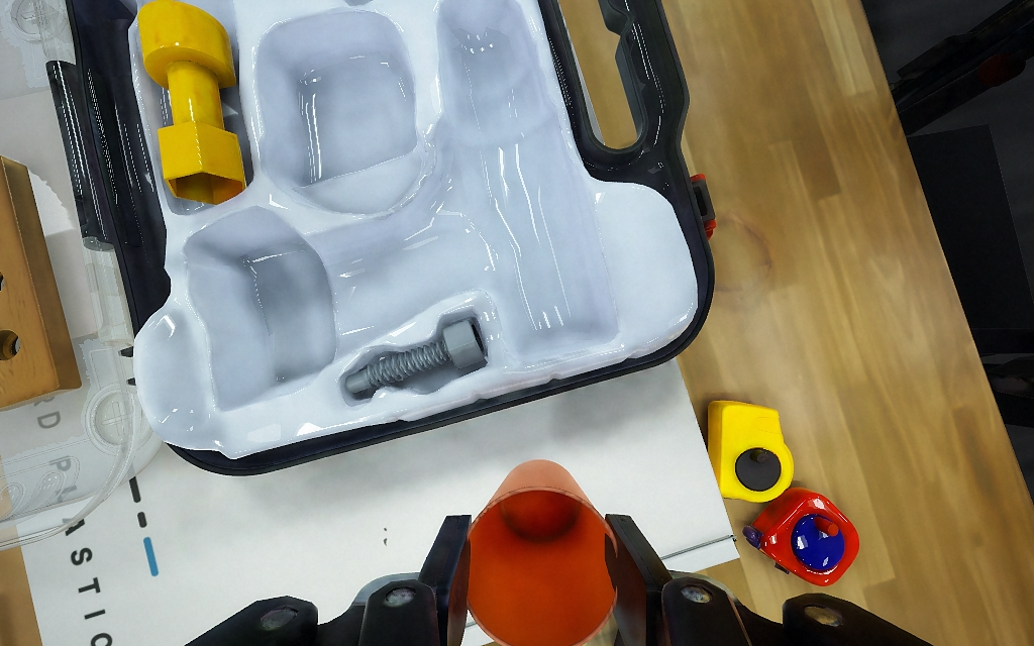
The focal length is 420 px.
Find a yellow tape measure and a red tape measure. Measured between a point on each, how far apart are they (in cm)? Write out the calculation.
Yellow tape measure: at (759, 470), depth ≈ 28.6 cm
Red tape measure: at (803, 542), depth ≈ 28.5 cm
Difference in the image plane ≈ 5.7 cm
Depth difference = 28.6 − 28.5 = 0.1 cm
Total distance = √(difference in the image plane² + depth difference²) = √(5.7² + 0.1²) = 5.7 cm
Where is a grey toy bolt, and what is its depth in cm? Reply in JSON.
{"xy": [460, 351], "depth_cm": 15.2}
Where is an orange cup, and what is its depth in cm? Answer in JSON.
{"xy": [524, 530], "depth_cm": 15.6}
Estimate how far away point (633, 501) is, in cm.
20.5
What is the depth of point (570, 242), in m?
0.180
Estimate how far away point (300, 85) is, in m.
0.190
